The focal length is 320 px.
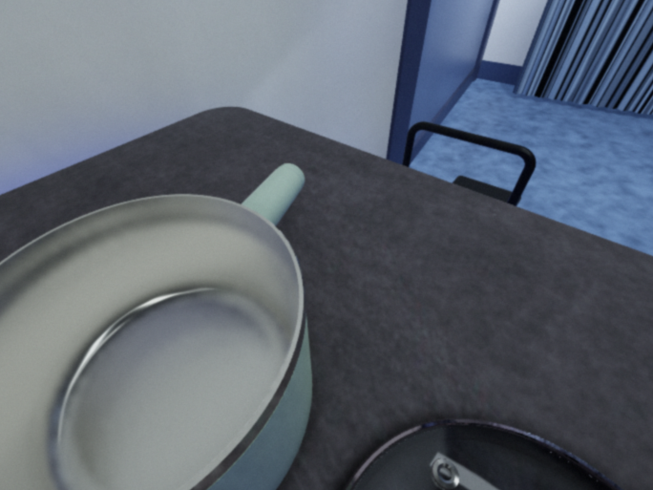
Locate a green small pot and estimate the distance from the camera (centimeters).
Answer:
(181, 387), 18.6 centimeters

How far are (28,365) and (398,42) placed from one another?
948mm

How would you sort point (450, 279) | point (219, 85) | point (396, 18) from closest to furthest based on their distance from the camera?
point (450, 279) → point (219, 85) → point (396, 18)

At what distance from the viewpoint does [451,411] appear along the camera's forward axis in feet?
0.617

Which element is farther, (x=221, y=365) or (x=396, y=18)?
(x=396, y=18)

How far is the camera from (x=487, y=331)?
0.732 ft

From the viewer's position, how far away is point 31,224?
0.299 m

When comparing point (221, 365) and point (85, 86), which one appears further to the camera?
point (85, 86)

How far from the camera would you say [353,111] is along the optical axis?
2.673ft

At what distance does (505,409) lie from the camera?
19.0 cm

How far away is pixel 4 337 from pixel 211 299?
0.369 ft

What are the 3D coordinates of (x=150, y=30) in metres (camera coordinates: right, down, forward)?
(-0.227, -0.274, 0.386)

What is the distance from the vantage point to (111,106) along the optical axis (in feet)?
1.277

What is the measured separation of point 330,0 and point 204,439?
0.707 meters

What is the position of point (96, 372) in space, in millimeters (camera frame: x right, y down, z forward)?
(-145, 80, 191)

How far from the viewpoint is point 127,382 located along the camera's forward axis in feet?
0.614

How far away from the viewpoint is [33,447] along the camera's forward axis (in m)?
0.152

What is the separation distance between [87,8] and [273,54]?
287mm
